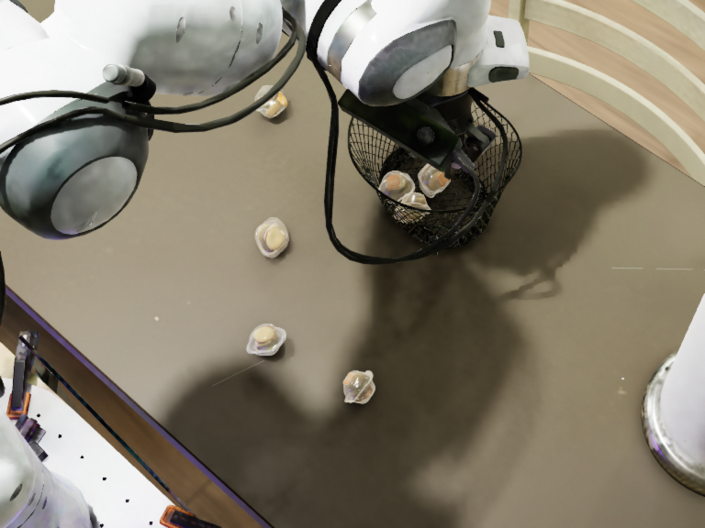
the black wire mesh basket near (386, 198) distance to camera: 4 ft
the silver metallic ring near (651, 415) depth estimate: 4 ft
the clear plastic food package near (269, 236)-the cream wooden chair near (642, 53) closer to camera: the clear plastic food package
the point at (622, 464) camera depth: 4 ft
